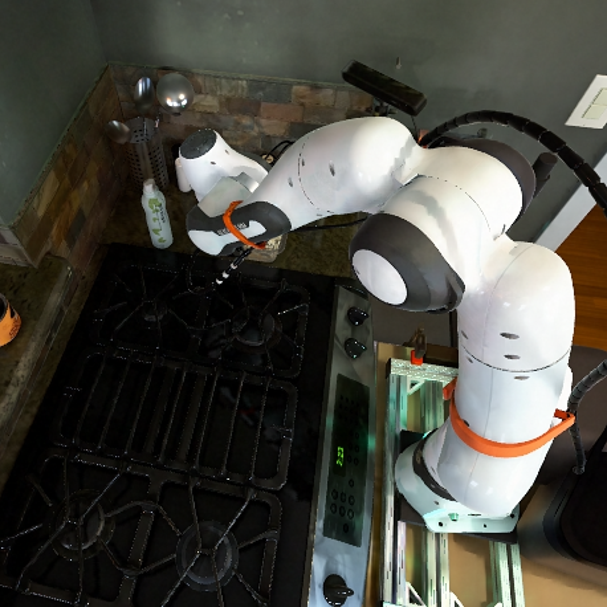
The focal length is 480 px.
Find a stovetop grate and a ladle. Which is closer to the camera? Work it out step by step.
Stovetop grate: at (131, 567), depth: about 77.2 cm
Ladle: at (174, 97), depth: about 107.1 cm
Compare the depths: 77.2 < 107.1
Closer to the camera: stovetop grate
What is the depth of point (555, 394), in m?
0.533
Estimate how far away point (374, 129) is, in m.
0.499
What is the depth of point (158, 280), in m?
1.138
